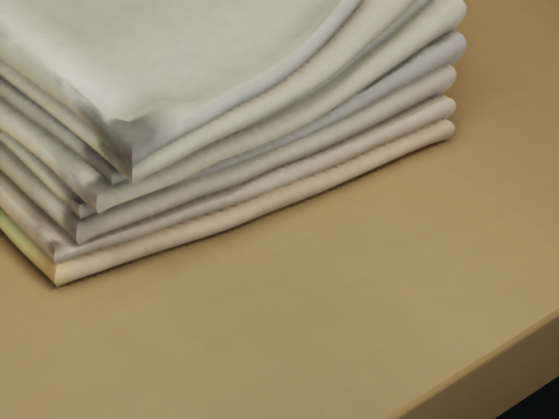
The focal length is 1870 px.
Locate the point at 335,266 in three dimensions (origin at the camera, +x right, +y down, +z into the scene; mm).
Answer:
(18, 19, 605)

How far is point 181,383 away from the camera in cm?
55.6

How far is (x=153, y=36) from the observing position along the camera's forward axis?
23.66 inches

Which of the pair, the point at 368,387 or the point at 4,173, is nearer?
the point at 368,387

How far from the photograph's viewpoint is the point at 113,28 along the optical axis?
60.4cm

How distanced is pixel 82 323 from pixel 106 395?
0.112ft

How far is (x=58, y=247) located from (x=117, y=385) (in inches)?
2.13

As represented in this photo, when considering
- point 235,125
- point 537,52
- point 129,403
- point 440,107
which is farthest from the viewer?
point 537,52

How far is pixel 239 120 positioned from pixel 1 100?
0.270 feet

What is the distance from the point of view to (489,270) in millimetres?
608

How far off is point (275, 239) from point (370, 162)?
2.00 inches

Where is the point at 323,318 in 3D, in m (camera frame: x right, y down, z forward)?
(0.014, 0.034, 0.584)

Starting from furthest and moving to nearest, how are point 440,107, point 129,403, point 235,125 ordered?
1. point 440,107
2. point 235,125
3. point 129,403

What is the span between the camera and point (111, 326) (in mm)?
576

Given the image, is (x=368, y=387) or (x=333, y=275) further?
(x=333, y=275)

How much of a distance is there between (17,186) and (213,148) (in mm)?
67

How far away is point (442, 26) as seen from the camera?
0.646 m

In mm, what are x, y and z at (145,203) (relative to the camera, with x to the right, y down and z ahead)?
(-43, -2, 593)

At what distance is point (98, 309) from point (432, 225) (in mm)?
119

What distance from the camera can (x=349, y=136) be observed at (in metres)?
0.640

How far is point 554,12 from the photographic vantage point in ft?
2.442

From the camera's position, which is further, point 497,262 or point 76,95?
point 497,262

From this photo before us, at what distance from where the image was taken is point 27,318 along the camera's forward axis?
57.7cm
